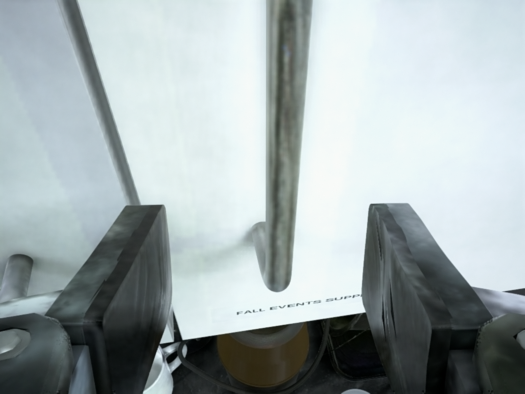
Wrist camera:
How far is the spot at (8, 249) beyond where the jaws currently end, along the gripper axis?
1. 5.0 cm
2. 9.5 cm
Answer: 1.
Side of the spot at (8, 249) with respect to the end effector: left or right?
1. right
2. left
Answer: 2.
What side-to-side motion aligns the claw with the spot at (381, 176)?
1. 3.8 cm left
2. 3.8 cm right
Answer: 2.
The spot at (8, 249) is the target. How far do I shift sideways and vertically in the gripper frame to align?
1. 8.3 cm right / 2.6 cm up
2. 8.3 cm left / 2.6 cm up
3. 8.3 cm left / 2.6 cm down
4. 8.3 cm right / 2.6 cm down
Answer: 3.
